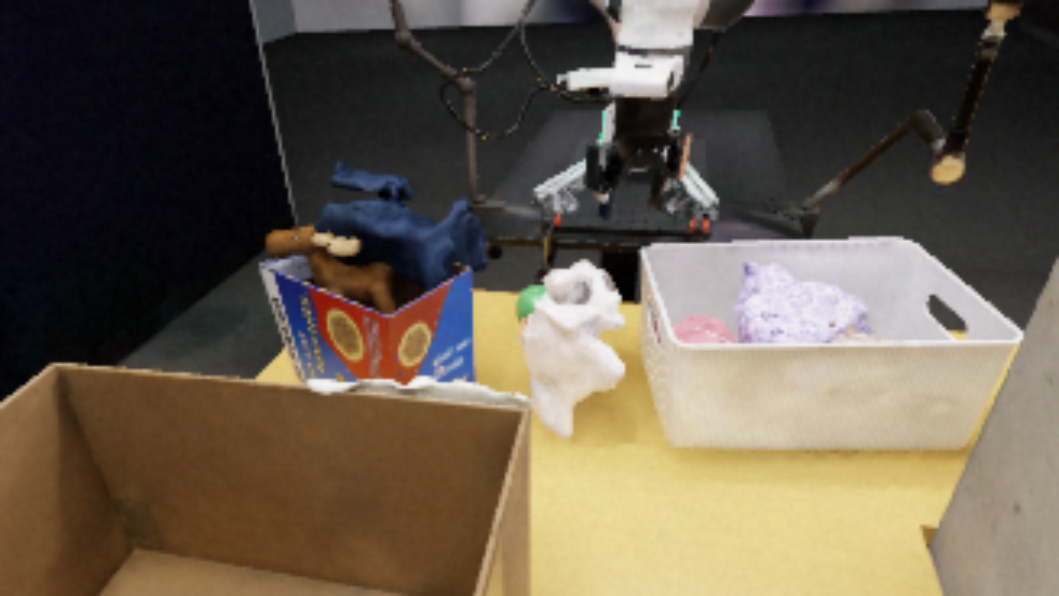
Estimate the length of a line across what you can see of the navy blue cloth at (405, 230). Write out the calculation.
Physical size: about 21.1 cm
Endpoints: (327, 205), (485, 256)
Apparent size = sqrt((485 - 327)^2 + (256 - 205)^2) = 166 px
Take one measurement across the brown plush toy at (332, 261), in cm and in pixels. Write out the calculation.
Physical size: about 16.9 cm
Endpoints: (268, 236), (391, 285)
Apparent size = sqrt((391 - 268)^2 + (285 - 236)^2) = 132 px
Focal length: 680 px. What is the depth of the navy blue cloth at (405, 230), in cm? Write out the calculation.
Depth = focal length * physical size / apparent size = 680 * 21.1 / 166 = 86.4 cm
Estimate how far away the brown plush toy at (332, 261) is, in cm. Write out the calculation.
Depth = focal length * physical size / apparent size = 680 * 16.9 / 132 = 87.1 cm
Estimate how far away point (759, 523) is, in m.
0.772
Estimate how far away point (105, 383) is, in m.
0.658
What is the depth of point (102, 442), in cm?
70.7
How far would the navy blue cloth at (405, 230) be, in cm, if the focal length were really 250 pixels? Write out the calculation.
Depth = focal length * physical size / apparent size = 250 * 21.1 / 166 = 31.8 cm
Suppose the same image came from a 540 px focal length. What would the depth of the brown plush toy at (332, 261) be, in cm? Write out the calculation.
Depth = focal length * physical size / apparent size = 540 * 16.9 / 132 = 69.1 cm
